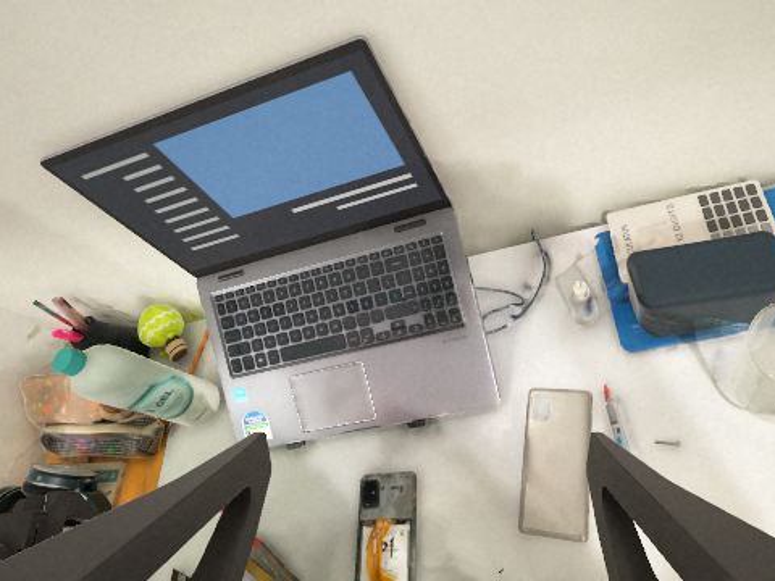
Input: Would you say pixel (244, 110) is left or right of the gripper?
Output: left
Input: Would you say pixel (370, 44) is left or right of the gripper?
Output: left
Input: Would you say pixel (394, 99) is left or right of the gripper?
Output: left
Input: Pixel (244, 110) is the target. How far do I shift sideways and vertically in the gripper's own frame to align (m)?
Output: 0.183 to the left, 0.052 up
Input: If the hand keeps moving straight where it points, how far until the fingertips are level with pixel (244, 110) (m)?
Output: 0.392
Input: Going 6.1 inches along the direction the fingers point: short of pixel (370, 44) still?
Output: Yes
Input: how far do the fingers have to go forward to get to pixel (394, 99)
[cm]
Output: 39.5
